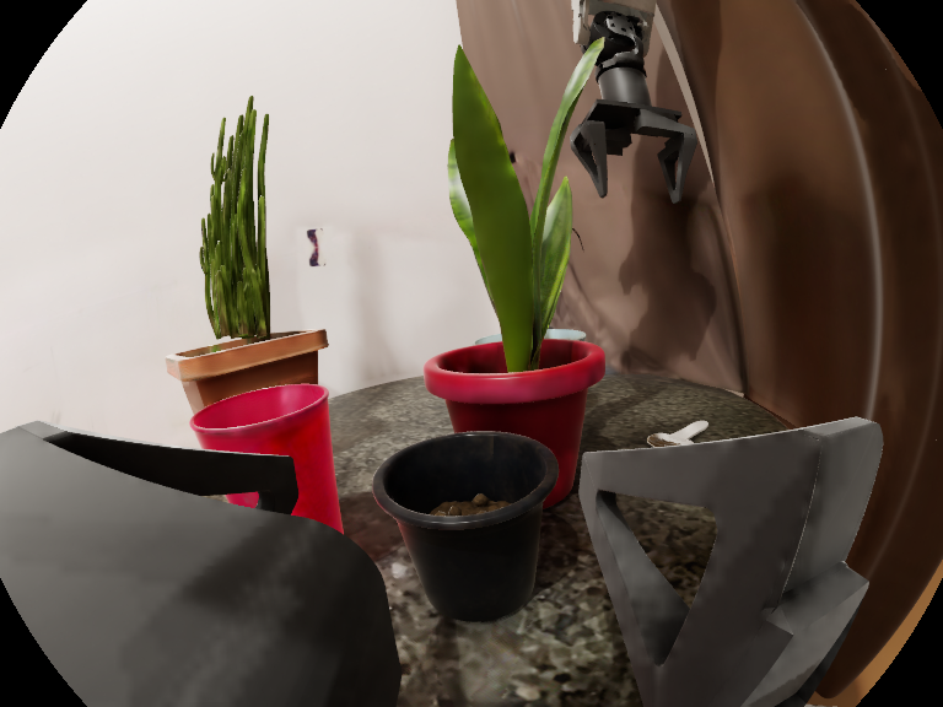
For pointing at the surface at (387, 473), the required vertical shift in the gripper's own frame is down.
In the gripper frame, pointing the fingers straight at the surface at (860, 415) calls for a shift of 40 centimetres to the right and 4 centimetres down.
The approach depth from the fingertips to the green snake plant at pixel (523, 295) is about 16 centimetres.
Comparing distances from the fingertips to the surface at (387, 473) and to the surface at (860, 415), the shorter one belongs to the surface at (387, 473).
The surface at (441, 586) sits 10 centimetres from the gripper's fingertips.
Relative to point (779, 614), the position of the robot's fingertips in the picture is higher.
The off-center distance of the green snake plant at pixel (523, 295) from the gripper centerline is 5 centimetres to the right.
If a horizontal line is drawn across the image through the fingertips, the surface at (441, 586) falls below it.
